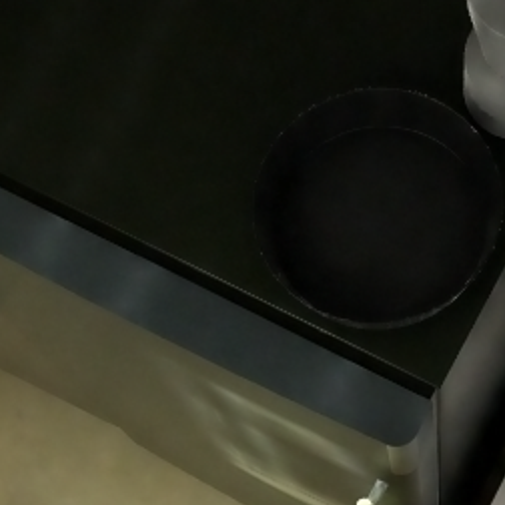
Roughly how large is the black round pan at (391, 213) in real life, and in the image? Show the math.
True size ≈ 27.9 cm
Opposite edges: (290, 293), (465, 118)
Size in the image = √((465 − 290)² + (293 − 118)²) = 247 px
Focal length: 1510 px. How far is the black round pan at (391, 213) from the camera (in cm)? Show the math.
Depth = focal length × true size / size in the image = 1510 × 27.9 / 247 = 170.6 cm
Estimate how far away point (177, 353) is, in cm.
181.5
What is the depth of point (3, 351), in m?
3.137
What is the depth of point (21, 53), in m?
1.875
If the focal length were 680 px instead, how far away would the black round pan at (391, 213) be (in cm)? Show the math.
Depth = focal length × true size / size in the image = 680 × 27.9 / 247 = 76.8 cm
